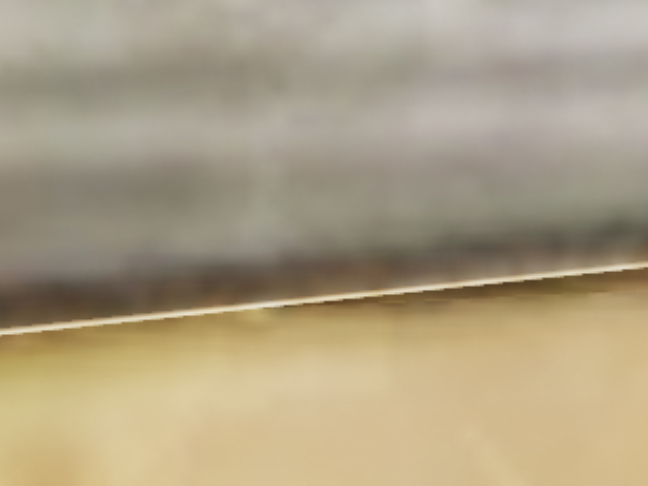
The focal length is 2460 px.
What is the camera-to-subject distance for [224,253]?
85mm

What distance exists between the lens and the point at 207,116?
0.273 feet

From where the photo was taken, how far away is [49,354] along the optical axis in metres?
0.088

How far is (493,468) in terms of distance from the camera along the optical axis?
9.1 cm

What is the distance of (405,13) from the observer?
83 mm

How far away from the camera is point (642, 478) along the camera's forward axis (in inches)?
3.62

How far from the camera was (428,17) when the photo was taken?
83mm

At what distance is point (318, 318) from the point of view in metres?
0.089
